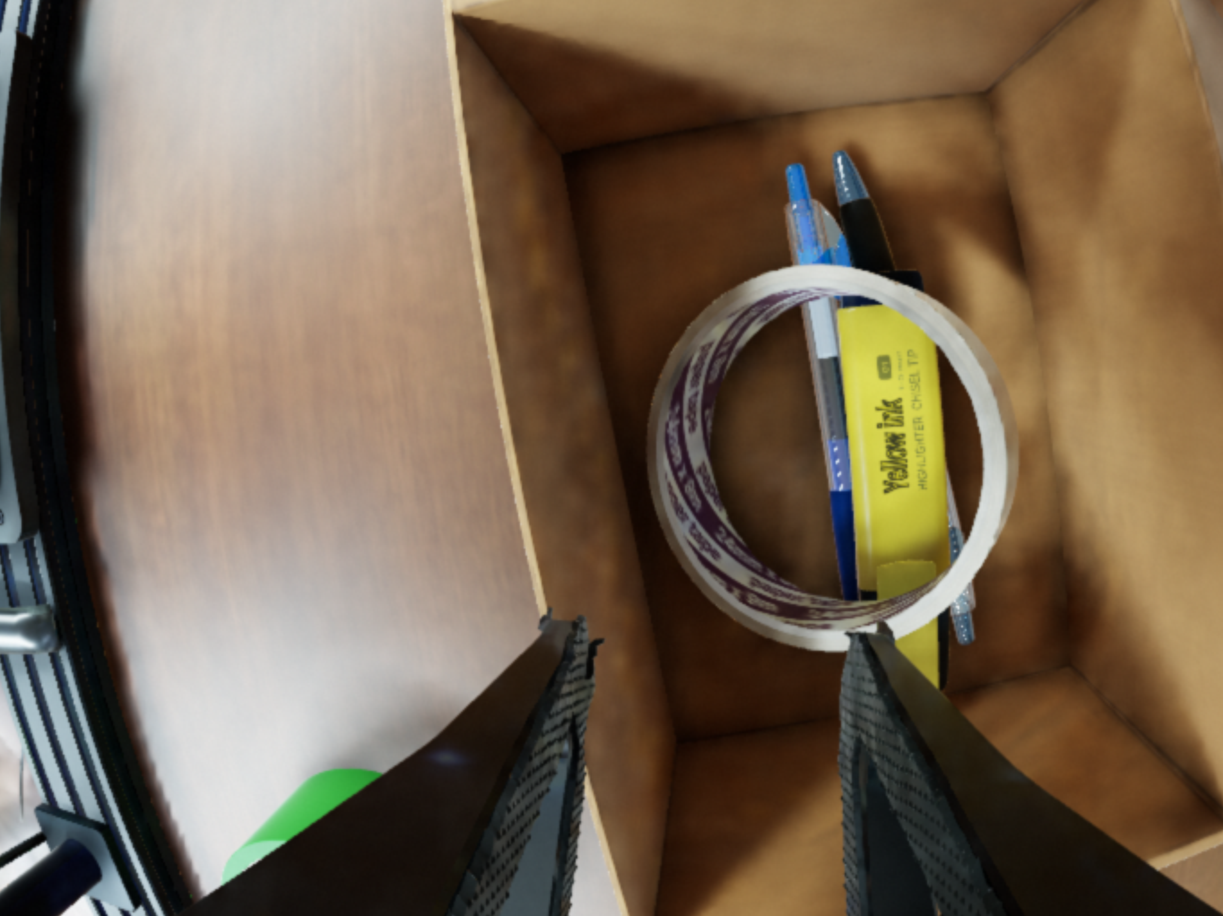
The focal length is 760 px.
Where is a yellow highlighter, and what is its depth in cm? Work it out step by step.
Pixel: (884, 422)
Opposite edges: (848, 444), (943, 437)
Size in pixels = sqrt((943 - 848)^2 + (444 - 437)^2) = 95 px
Real size ≈ 2.5 cm
Depth = focal length * real size / size in pixels = 760 * 2.5 / 95 = 20.0 cm
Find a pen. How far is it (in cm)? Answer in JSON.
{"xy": [870, 237], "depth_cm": 19.6}
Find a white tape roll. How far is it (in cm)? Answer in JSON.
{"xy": [705, 544], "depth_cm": 19.5}
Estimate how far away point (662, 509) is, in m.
0.192
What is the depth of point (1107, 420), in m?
0.173
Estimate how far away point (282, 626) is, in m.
0.229
